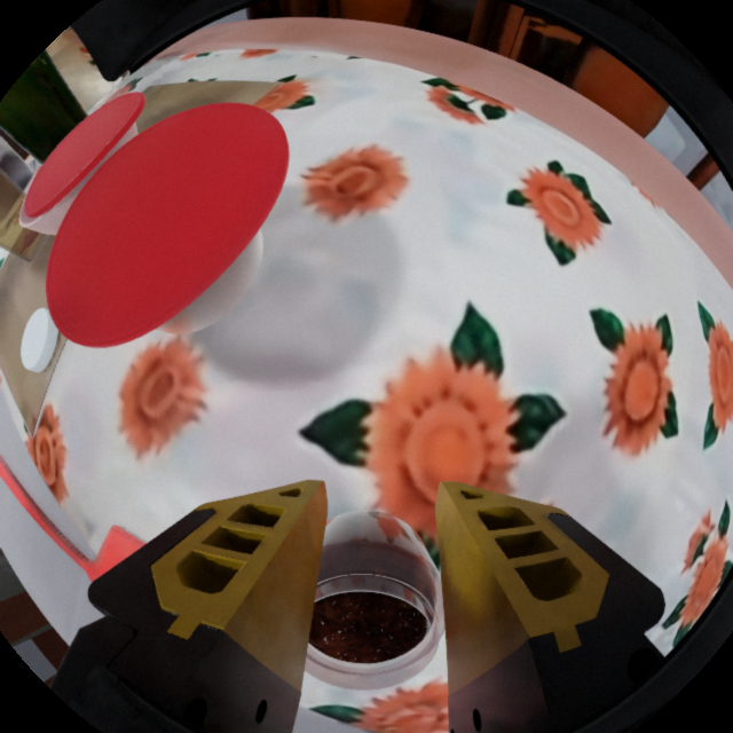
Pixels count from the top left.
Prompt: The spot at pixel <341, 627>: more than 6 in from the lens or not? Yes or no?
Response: No.

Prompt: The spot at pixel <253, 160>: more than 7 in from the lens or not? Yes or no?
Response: No.

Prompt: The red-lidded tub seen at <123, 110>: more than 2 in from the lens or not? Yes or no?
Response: Yes.

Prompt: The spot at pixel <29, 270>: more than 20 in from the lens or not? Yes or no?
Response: No.

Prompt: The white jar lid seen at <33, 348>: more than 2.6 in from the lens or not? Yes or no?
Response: Yes.

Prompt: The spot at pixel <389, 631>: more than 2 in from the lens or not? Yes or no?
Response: Yes.

